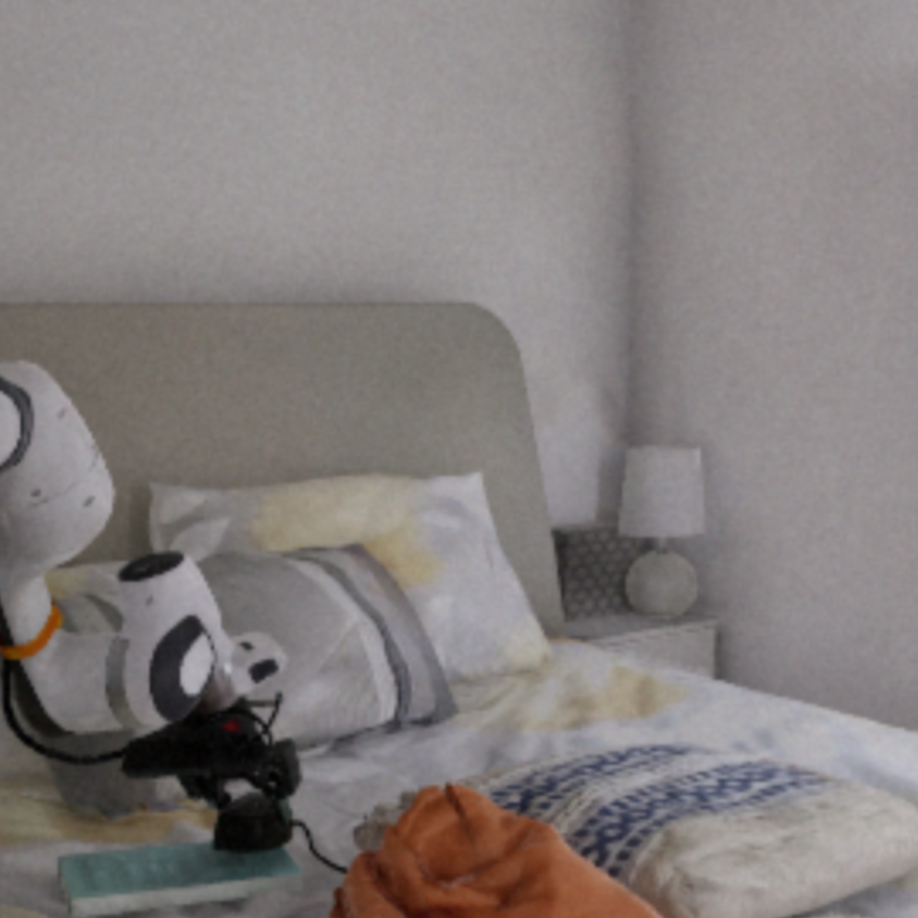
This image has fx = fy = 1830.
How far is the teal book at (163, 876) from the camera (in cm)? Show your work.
Physical size: about 23.9 cm
Edge pixels: (61, 887), (295, 864)
Size in the image = sqrt((295 - 61)^2 + (887 - 864)^2) = 235 px
Distance = focal length * physical size / size in the image = 1830 * 23.9 / 235 = 186.1 cm
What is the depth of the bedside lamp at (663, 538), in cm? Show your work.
Physical size: about 33.3 cm
Edge pixels: (663, 446), (663, 617)
Size in the image = 617 - 446 = 171 px
Distance = focal length * physical size / size in the image = 1830 * 33.3 / 171 = 356.4 cm
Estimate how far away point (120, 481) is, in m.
2.795
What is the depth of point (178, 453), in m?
2.871
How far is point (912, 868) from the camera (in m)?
2.031
